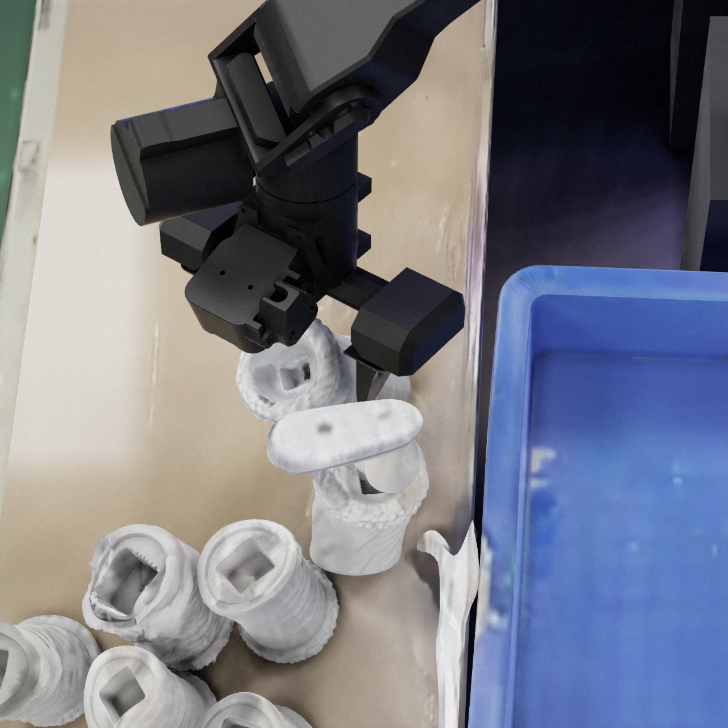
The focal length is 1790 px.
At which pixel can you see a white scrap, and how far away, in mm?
[450, 628], 1090 mm

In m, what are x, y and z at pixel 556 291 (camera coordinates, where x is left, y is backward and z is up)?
(-0.123, -1.138, 0.046)

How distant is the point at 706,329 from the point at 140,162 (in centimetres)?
43.5

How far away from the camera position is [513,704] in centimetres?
116.6

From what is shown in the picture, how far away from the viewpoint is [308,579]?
1.06 m

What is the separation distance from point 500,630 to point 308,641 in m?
0.12

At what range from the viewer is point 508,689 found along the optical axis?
1077 millimetres

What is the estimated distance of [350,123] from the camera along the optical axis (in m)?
0.89

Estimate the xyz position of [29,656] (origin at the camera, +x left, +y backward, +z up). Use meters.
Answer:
(0.189, -1.008, -0.165)

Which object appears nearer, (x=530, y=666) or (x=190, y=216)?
(x=190, y=216)

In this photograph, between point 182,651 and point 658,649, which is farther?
point 658,649

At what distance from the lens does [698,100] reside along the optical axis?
193.5cm

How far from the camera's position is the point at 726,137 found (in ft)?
3.98

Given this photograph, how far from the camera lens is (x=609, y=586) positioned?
3.901 ft

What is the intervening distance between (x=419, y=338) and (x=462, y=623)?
0.20 meters

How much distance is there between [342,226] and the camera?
3.257 ft

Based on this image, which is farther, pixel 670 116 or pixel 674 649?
pixel 670 116

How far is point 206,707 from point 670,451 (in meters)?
0.36
